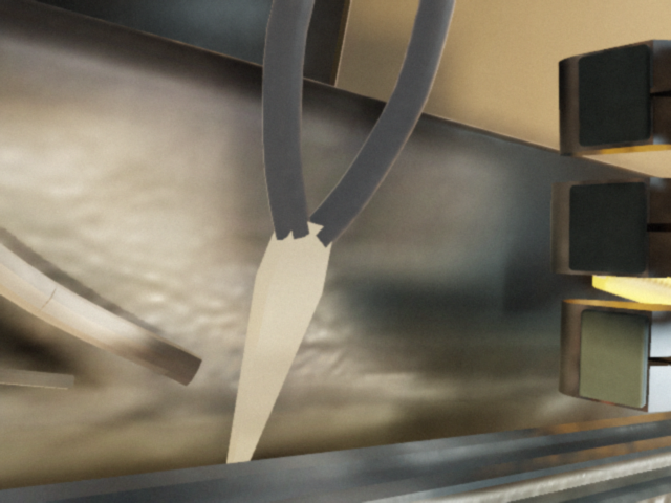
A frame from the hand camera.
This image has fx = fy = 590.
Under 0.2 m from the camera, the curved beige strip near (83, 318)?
Yes.

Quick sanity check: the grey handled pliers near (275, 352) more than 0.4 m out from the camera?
No.

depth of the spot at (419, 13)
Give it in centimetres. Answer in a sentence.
From the lens, the spot at (419, 13) is about 16.0 cm away.

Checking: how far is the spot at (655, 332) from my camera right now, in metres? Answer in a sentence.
Along the camera's viewing axis, the spot at (655, 332) is 0.140 m out.

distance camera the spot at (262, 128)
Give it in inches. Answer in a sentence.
In this image, the depth of the spot at (262, 128) is roughly 5.7 in.

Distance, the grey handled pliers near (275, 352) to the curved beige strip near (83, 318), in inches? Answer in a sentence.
distance from the grey handled pliers near (275, 352) to the curved beige strip near (83, 318) is roughly 1.9 in

